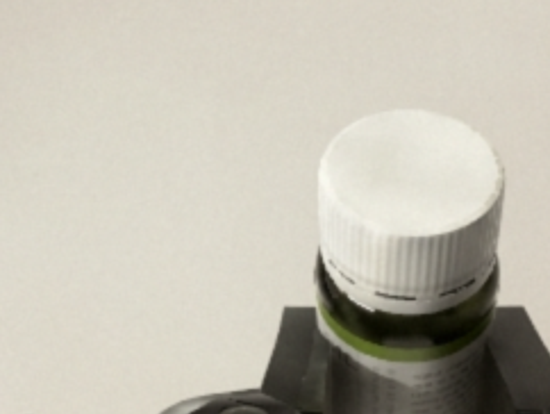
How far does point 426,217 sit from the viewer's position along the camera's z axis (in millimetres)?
94

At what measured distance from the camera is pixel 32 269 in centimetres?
26.6

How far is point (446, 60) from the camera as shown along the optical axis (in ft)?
0.87

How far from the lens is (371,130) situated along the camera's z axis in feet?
0.34

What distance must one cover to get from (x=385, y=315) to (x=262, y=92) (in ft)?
0.58

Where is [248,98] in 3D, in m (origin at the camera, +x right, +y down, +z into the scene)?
(-0.008, -0.033, 0.274)

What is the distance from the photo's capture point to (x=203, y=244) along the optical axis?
0.26 meters

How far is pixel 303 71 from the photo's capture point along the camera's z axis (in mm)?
274

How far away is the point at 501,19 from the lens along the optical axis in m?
0.27

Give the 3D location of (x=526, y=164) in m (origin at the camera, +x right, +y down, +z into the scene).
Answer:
(0.071, -0.012, 0.244)

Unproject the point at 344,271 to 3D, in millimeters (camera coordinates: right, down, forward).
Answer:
(8, 7, 102)

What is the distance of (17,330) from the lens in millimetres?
258

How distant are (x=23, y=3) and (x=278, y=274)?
0.457 feet

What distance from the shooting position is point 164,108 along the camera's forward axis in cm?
28.0
